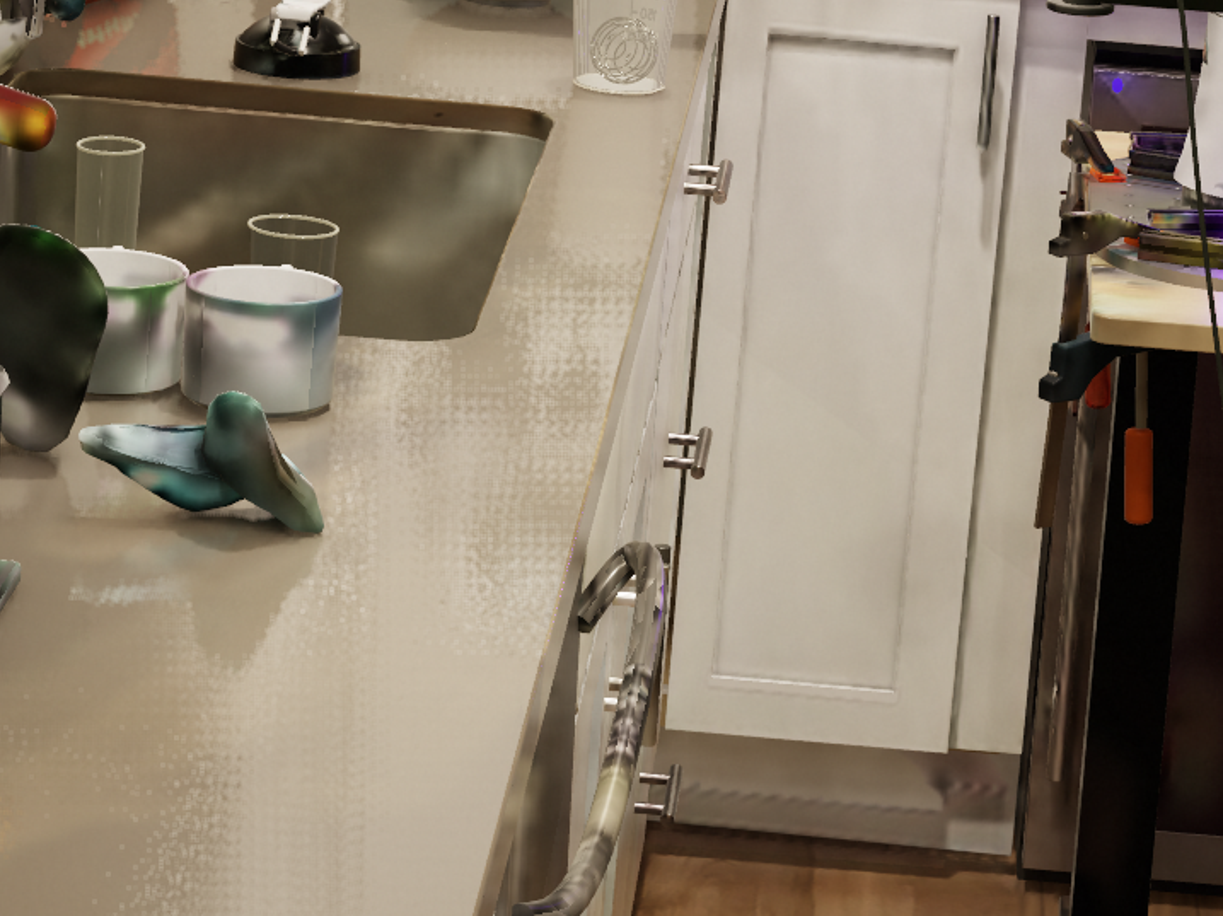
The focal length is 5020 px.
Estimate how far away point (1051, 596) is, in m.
4.811
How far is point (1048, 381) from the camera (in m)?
3.885
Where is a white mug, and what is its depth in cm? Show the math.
Position in the image: (260, 307)
Endpoints: (184, 337), (337, 343)
Apparent size = √((337 − 184)² + (343 − 337)²) = 153 px
Real size ≈ 8.6 cm
Depth = focal length × real size / apparent size = 5020 × 8.6 / 153 = 282.2 cm
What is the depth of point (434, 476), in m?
2.747
